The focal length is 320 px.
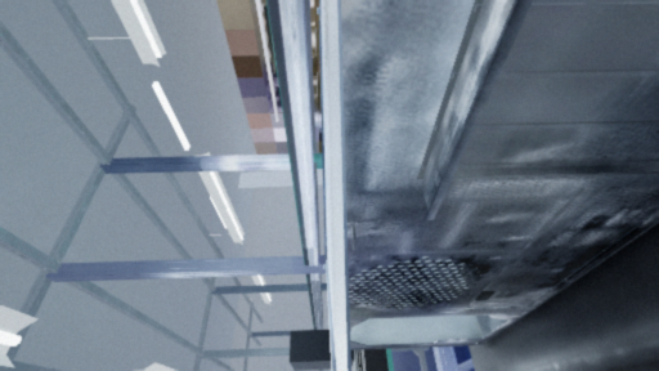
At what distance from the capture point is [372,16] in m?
0.078

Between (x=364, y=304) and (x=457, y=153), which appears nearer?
(x=457, y=153)

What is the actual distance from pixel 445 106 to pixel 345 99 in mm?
35

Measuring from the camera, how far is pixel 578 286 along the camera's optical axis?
0.210 metres

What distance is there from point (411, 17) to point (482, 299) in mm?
216

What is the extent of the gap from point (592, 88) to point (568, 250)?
0.381 ft

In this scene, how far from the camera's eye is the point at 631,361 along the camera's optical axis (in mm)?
175

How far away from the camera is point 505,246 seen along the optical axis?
17.0cm

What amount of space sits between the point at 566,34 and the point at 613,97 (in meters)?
0.035

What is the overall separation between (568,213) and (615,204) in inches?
0.77

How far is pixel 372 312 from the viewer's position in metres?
0.244

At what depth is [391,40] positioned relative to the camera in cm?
8.3

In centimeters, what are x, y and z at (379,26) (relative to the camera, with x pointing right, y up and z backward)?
(1.2, 3.9, -8.0)

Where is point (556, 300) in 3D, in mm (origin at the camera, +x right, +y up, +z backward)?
(162, -82, -230)

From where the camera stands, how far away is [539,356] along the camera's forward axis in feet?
0.817

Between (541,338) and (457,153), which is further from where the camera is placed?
(541,338)

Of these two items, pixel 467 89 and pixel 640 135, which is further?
pixel 640 135

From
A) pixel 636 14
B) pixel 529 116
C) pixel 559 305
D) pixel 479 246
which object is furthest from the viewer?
pixel 559 305

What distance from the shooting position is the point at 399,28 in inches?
3.16

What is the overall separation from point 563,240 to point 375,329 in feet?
0.717

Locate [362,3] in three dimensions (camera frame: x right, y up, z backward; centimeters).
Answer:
(0.8, 4.3, -7.5)

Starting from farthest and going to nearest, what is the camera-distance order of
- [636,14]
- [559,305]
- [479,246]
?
1. [559,305]
2. [479,246]
3. [636,14]

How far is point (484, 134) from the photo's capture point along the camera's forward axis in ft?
0.380
